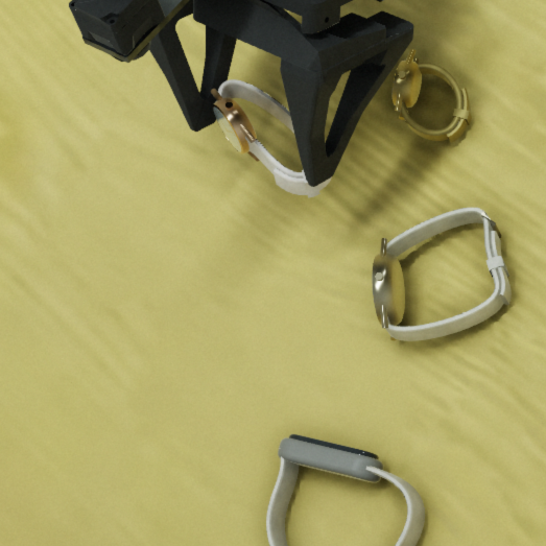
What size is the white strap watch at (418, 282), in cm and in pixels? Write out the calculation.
Real size ≈ 5.9 cm
Edge pixels: (373, 298), (501, 255)
Size in the image = sqrt((501 - 373)^2 + (298 - 255)^2) = 135 px
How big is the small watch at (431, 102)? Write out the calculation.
Real size ≈ 4.1 cm
Edge pixels: (395, 74), (465, 128)
Size in the image = sqrt((465 - 395)^2 + (128 - 74)^2) = 88 px
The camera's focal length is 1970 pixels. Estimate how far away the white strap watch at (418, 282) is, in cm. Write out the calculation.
Distance from the camera = focal length * real size / size in the image = 1970 * 5.9 / 135 = 86.1 cm
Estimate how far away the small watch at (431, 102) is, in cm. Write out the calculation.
Distance from the camera = focal length * real size / size in the image = 1970 * 4.1 / 88 = 91.8 cm
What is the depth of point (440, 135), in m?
0.897
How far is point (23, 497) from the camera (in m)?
0.932
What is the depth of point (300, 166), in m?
0.933
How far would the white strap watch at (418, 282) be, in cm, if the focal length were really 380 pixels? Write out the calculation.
Distance from the camera = focal length * real size / size in the image = 380 * 5.9 / 135 = 16.6 cm
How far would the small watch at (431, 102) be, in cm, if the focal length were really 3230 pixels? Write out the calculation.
Distance from the camera = focal length * real size / size in the image = 3230 * 4.1 / 88 = 150.5 cm
